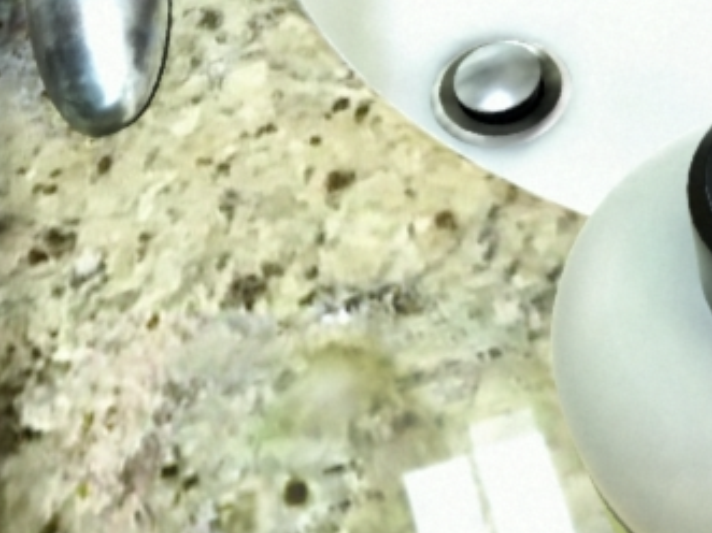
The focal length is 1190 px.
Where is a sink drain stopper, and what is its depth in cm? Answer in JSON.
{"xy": [476, 84], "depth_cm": 50.1}
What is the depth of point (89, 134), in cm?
36.9
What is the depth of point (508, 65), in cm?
49.9
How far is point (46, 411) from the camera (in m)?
0.323
